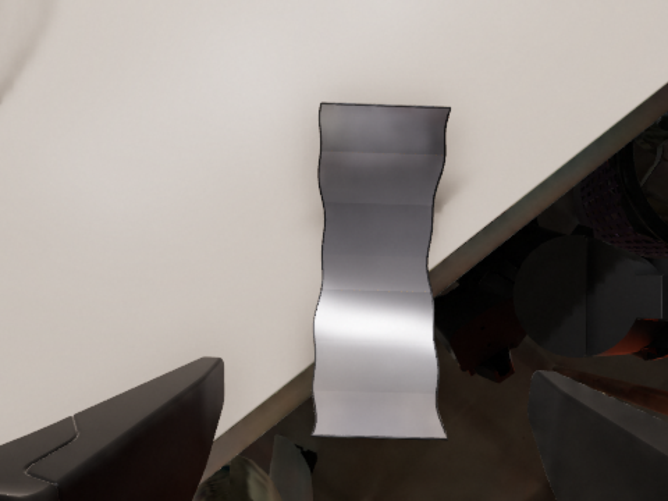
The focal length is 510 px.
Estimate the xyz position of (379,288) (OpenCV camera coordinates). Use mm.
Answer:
(12, 10, 134)

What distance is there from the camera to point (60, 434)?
0.07 metres

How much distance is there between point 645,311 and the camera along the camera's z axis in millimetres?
214

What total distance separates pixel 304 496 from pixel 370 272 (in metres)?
0.31

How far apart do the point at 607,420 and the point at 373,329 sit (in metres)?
0.06

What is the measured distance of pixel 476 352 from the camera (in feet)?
1.11

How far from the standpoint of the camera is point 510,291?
0.32m

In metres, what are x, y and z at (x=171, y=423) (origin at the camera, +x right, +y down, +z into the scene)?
(-0.025, 0.026, 0.079)

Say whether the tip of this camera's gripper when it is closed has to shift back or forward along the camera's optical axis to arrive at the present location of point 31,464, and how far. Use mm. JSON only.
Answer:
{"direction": "back", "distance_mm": 47}

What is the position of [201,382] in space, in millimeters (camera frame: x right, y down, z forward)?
(-23, 23, 89)

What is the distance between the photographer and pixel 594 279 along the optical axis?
230 mm

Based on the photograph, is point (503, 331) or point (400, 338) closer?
point (400, 338)

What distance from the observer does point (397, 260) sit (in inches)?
5.30

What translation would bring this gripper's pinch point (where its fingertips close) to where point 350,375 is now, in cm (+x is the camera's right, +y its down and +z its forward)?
(-0.5, 0.1, 1.6)

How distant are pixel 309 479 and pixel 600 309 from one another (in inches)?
11.84

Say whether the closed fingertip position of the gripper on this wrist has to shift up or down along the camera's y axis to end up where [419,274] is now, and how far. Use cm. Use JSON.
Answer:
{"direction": "up", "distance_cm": 2.2}

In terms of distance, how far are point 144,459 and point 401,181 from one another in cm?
8.6

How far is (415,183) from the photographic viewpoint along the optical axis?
0.425ft

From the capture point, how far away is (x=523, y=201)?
15.7cm

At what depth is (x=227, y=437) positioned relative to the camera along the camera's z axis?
5.92 inches

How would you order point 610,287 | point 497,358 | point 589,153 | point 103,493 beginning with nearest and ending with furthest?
point 103,493, point 589,153, point 610,287, point 497,358

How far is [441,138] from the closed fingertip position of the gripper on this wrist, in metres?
0.06

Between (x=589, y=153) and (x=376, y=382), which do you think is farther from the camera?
(x=589, y=153)

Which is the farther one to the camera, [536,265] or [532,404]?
[536,265]

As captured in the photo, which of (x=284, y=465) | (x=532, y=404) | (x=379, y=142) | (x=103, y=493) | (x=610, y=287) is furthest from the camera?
(x=284, y=465)

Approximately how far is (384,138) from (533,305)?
0.16m
